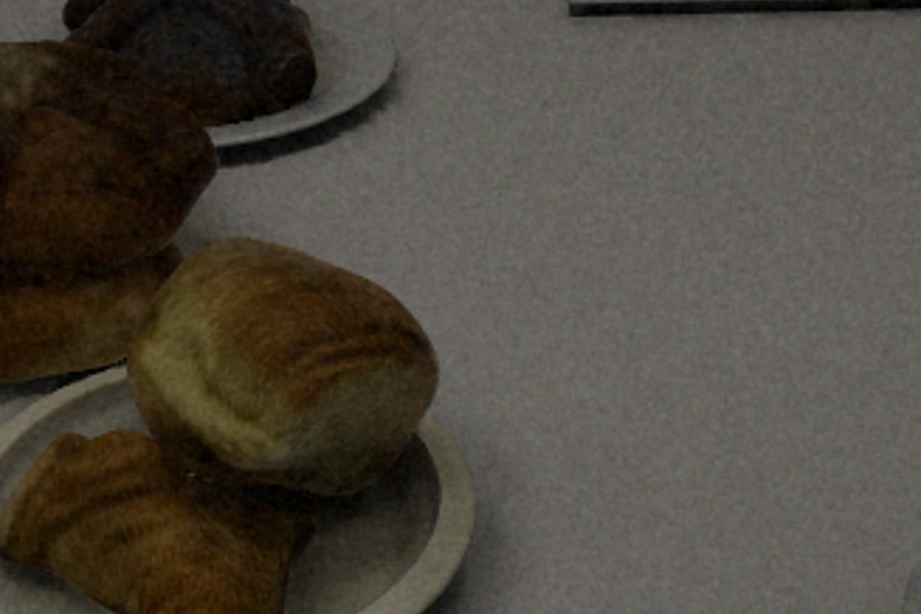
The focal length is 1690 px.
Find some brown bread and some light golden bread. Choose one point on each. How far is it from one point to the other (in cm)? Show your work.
Brown bread: at (60, 192), depth ≈ 54.5 cm
Light golden bread: at (297, 336), depth ≈ 43.1 cm
Difference across the image ≈ 8.3 cm
Depth difference = 54.5 - 43.1 = 11.4 cm
Straight-line distance = √(difference across the image² + depth difference²) = √(8.3² + 11.4²) = 14.1 cm
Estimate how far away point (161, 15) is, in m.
0.75
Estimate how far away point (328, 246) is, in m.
0.63
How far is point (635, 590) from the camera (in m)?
0.45
